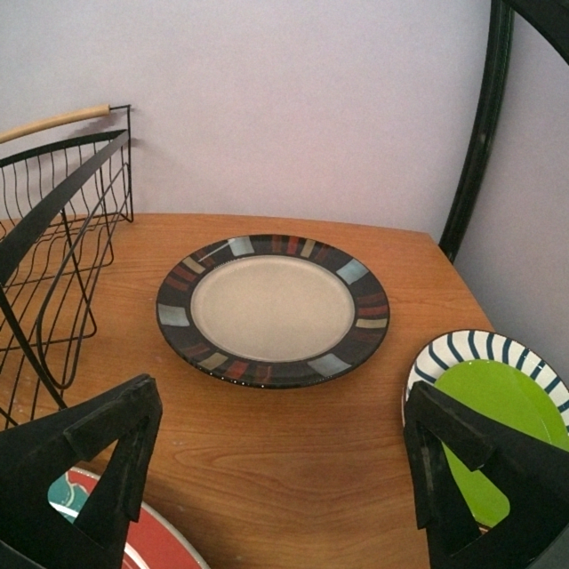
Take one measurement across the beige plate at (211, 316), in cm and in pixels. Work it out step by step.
True size ~ 21.4 cm
Opposite edges: (155, 311), (390, 311)
Apparent size = 390 - 155 = 235 px
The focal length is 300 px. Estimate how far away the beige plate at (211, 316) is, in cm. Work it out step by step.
Depth = focal length * true size / apparent size = 300 * 21.4 / 235 = 27.3 cm
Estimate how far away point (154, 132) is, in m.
0.393
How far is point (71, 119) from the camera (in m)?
0.322
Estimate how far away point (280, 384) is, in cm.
19.1
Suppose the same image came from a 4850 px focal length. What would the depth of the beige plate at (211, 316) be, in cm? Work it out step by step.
Depth = focal length * true size / apparent size = 4850 * 21.4 / 235 = 441.7 cm
